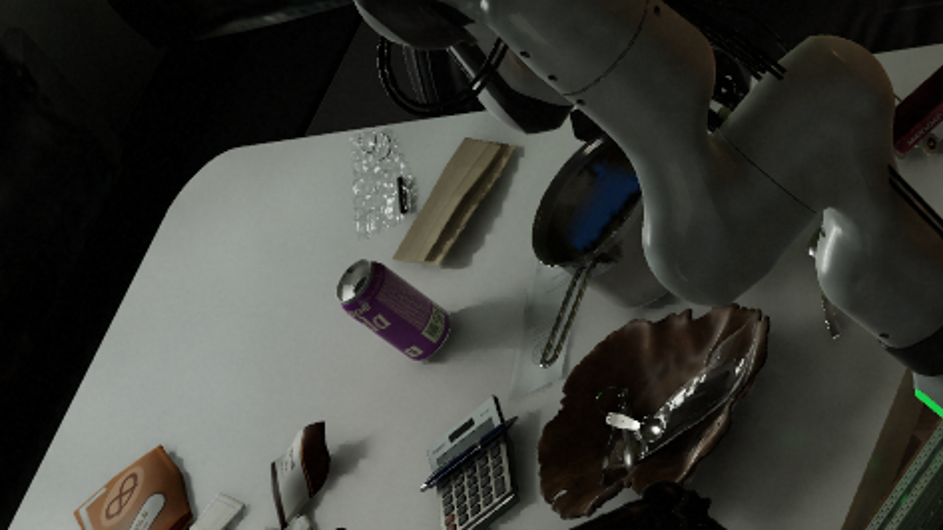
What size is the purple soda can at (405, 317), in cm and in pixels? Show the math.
True size ≈ 13.3 cm
Endpoints: (343, 273), (442, 344)
Size in pixels = √((442 - 343)² + (344 - 273)²) = 122 px
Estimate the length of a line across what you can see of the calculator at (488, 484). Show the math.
True size ≈ 10.3 cm
Endpoints: (440, 522), (516, 464)
Size in pixels = √((516 - 440)² + (522 - 464)²) = 96 px
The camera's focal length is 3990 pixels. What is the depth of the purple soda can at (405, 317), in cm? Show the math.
Distance from the camera = focal length × true size / size in pixels = 3990 × 13.3 / 122 = 435.0 cm
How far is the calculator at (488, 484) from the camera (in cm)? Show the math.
Distance from the camera = focal length × true size / size in pixels = 3990 × 10.3 / 96 = 428.1 cm
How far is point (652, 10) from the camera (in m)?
3.198
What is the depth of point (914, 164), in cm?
390.7
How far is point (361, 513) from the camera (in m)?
4.285
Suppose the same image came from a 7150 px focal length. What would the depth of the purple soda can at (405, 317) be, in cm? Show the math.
Distance from the camera = focal length × true size / size in pixels = 7150 × 13.3 / 122 = 779.5 cm
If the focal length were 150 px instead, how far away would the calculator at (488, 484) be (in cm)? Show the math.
Distance from the camera = focal length × true size / size in pixels = 150 × 10.3 / 96 = 16.1 cm
